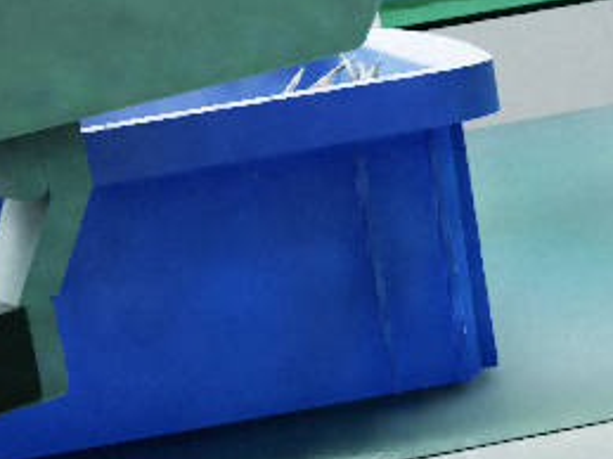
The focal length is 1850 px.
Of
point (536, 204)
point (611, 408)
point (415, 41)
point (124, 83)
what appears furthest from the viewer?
point (536, 204)

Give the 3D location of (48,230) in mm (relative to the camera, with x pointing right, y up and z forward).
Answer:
(-43, 0, 309)

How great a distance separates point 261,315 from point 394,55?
0.286ft

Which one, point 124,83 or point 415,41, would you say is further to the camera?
point 415,41

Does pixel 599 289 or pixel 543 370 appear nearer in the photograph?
pixel 543 370

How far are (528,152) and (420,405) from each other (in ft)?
1.164

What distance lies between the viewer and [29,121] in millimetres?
298

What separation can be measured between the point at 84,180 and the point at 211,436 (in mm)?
107

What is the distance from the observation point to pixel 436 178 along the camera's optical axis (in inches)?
15.78

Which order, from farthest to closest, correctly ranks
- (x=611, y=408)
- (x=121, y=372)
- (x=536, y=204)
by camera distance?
(x=536, y=204), (x=121, y=372), (x=611, y=408)

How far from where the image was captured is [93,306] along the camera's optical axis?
1.310 feet

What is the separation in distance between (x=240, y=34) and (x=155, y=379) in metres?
0.113

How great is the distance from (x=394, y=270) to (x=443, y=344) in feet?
0.065

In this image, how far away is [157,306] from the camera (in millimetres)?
401

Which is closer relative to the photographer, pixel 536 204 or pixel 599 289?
pixel 599 289

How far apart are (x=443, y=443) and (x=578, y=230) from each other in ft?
0.681

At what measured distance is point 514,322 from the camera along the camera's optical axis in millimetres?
462

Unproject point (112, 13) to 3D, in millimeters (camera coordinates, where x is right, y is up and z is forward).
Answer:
(-32, 36, 303)

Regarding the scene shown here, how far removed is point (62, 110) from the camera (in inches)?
11.83

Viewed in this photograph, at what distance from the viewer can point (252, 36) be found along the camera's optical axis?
12.45 inches

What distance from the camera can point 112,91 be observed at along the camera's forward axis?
304 mm

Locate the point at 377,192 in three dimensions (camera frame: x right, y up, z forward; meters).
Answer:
(0.015, 0.008, 0.403)

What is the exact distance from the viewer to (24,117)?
29.7 centimetres
